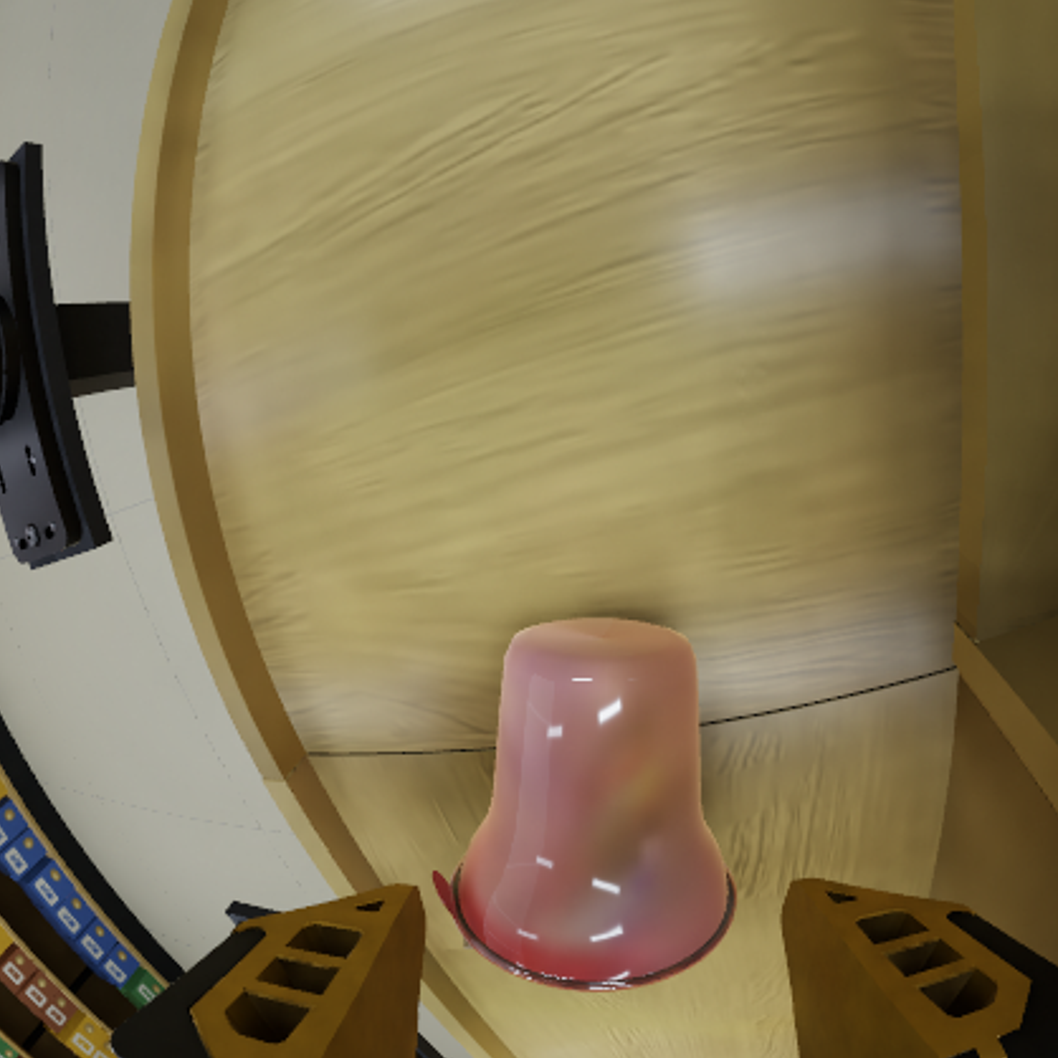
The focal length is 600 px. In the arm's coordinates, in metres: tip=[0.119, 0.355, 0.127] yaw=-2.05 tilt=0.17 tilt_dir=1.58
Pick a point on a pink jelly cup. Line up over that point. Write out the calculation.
Pink jelly cup: at (616, 730)
Going straight down, the gripper lands at: (619, 817)
Error right in the image ≈ -0.002 m
Error up in the image ≈ 0.021 m
Image right, in the arm's axes = (cos(yaw), sin(yaw)) = (cos(-2.05), sin(-2.05)) = (-0.461, -0.887)
Image up, in the arm's axes = (-sin(yaw), cos(yaw)) = (0.887, -0.461)
Move = error right × image right + error up × image up = -0.002 × (-0.461, -0.887) + 0.021 × (0.887, -0.461) = (0.020, -0.008) m
Target = tip + move = (0.119, 0.355) + (0.020, -0.008) = (0.139, 0.347) m
Length of the move = √(0.020² + (-0.008)²) = 0.022 m
Lined up before the move (within 0.02 m)? 0.022 ≥ 0.02, so no
